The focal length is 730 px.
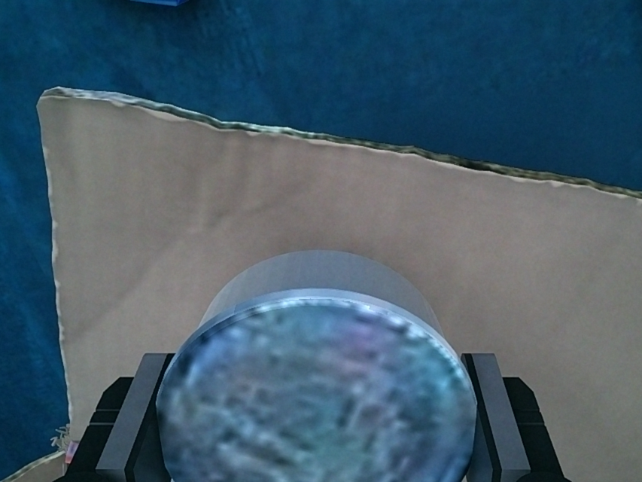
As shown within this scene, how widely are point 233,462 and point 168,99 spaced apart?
0.284 m

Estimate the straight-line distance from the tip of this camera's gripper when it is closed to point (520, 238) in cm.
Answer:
7.0

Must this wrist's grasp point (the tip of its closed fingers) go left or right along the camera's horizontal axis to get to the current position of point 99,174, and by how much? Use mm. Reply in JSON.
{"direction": "left", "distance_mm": 58}

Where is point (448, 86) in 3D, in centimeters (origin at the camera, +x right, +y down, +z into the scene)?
(6.9, -8.3, 39.0)

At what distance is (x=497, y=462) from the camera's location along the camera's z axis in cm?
12.7

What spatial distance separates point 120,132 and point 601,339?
0.149 m

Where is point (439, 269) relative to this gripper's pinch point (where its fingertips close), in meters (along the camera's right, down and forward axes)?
(0.033, -0.025, 0.039)

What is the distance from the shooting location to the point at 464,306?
210 millimetres

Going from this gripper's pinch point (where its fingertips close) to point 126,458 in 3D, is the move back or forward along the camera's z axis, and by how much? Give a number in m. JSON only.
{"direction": "back", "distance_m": 0.033}

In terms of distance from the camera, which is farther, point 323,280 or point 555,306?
point 555,306

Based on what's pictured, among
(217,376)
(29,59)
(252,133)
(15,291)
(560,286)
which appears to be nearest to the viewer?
(217,376)

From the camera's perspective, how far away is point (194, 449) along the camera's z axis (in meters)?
0.147

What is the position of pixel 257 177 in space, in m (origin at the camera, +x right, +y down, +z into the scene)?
(-0.017, -0.017, 0.190)

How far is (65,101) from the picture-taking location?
6.89 inches

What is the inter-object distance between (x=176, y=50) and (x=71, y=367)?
0.199 meters

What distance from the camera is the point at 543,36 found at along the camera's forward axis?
0.376 meters

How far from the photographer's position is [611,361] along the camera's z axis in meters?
0.222

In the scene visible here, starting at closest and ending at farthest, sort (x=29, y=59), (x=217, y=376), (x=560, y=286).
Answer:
(x=217, y=376) → (x=560, y=286) → (x=29, y=59)

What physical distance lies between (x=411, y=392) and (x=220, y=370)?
37mm

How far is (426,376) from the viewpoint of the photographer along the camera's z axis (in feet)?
0.451

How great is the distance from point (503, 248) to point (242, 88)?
0.765 ft

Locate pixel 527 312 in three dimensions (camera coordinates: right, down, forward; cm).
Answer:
(6.0, 2.1, 21.0)

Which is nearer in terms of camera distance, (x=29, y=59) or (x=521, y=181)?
(x=521, y=181)

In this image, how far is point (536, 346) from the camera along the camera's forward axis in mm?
219

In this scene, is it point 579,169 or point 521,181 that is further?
point 579,169

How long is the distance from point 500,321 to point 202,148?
99 mm

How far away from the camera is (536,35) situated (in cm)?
37.6
